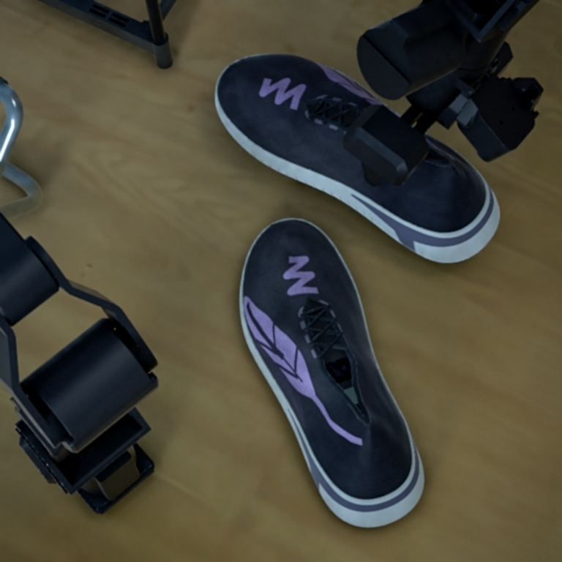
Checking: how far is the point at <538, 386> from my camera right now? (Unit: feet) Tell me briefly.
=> Close to 4.3 ft.
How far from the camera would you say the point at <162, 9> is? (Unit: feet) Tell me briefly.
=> Depth: 4.8 ft.
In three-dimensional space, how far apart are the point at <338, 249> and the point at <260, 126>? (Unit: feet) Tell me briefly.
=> My estimate is 0.4 ft.
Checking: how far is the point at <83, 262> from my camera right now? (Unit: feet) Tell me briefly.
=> Estimated at 4.5 ft.
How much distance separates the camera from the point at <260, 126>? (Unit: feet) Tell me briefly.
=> Its depth is about 4.4 ft.
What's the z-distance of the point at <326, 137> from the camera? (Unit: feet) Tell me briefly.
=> About 4.3 ft from the camera.
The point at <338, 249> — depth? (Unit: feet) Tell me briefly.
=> Around 4.5 ft.
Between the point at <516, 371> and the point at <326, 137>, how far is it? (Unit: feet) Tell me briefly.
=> About 0.9 ft apart.
